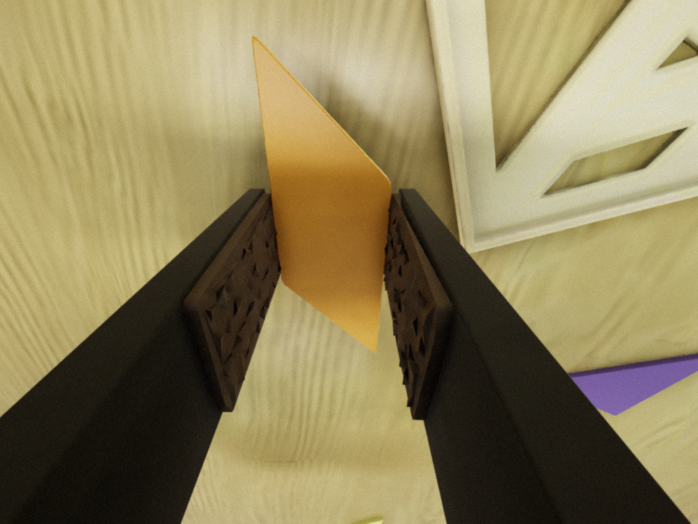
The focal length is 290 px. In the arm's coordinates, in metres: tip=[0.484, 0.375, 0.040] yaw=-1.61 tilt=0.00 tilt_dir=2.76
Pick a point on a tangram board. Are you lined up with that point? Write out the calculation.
Tangram board: at (573, 128)
Going straight down, the gripper lands at: (335, 193)
Error right in the picture ≈ 0.076 m
Error up in the picture ≈ 0.022 m
Picture right, in the arm's axes = (cos(yaw), sin(yaw)) = (cos(-1.61), sin(-1.61)) = (-0.039, -0.999)
Picture up, in the arm's axes = (-sin(yaw), cos(yaw)) = (0.999, -0.039)
Move = error right * picture right + error up * picture up = 0.076 * (-0.039, -0.999) + 0.022 * (0.999, -0.039) = (0.019, -0.077) m
New position = tip + move = (0.484, 0.375) + (0.019, -0.077) = (0.503, 0.298) m
Distance to move = sqrt(0.019^2 + (-0.077)^2) = 0.079 m
Lined up (within 0.02 m)? 0.079 >= 0.02, so no
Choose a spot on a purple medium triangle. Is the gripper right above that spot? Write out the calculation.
Purple medium triangle: at (604, 387)
Going straight down, the gripper lands at: (335, 193)
Error right in the picture ≈ 0.142 m
Error up in the picture ≈ -0.105 m
Picture right, in the arm's axes = (cos(yaw), sin(yaw)) = (cos(-1.61), sin(-1.61)) = (-0.039, -0.999)
Picture up, in the arm's axes = (-sin(yaw), cos(yaw)) = (0.999, -0.039)
Move = error right * picture right + error up * picture up = 0.142 * (-0.039, -0.999) + (-0.105) * (0.999, -0.039) = (-0.110, -0.138) m
New position = tip + move = (0.484, 0.375) + (-0.110, -0.138) = (0.374, 0.237) m
Distance to move = sqrt((-0.110)^2 + (-0.138)^2) = 0.176 m
Lined up (within 0.02 m)? 0.176 >= 0.02, so no
